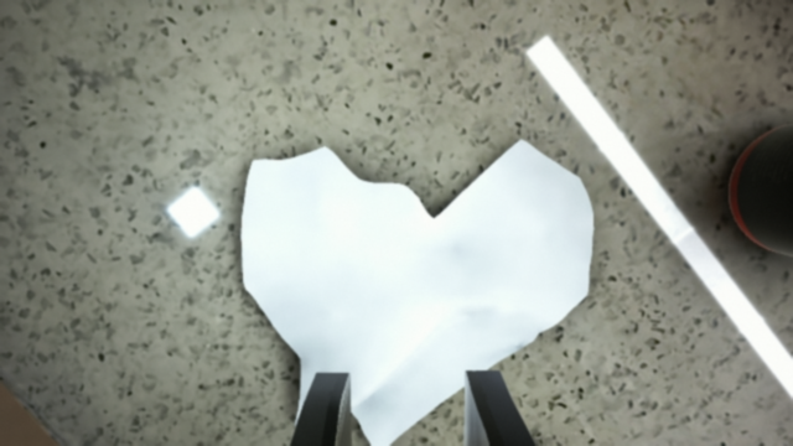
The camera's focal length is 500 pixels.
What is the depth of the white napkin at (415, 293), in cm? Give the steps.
Real size ~ 12.5 cm
Endpoints: (255, 299), (588, 287)
Size in the image = sqrt((588 - 255)**2 + (299 - 287)**2) = 333 px
Distance from the camera = focal length * real size / size in the image = 500 * 12.5 / 333 = 18.8 cm
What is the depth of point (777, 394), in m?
0.20
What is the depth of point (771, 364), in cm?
20.2
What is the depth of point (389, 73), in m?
0.19
